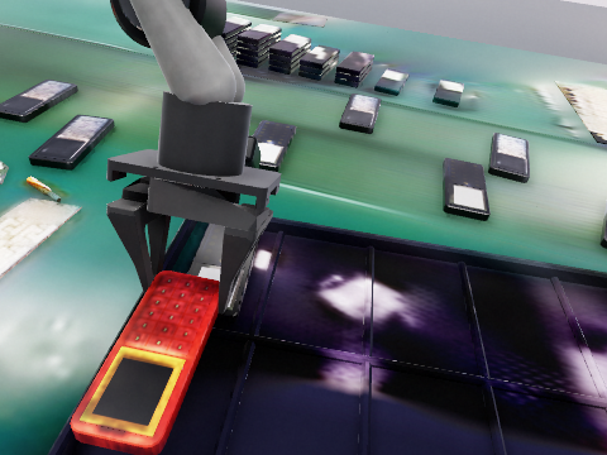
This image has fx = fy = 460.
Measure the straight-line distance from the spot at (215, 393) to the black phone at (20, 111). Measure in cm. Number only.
51.5
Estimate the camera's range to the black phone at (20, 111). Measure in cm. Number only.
62.3
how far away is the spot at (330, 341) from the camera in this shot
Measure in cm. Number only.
37.8
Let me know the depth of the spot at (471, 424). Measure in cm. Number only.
33.3
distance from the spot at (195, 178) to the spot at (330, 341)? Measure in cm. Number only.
18.1
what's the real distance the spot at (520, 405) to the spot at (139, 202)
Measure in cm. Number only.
31.4
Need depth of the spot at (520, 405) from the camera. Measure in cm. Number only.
34.9
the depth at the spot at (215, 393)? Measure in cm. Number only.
33.0
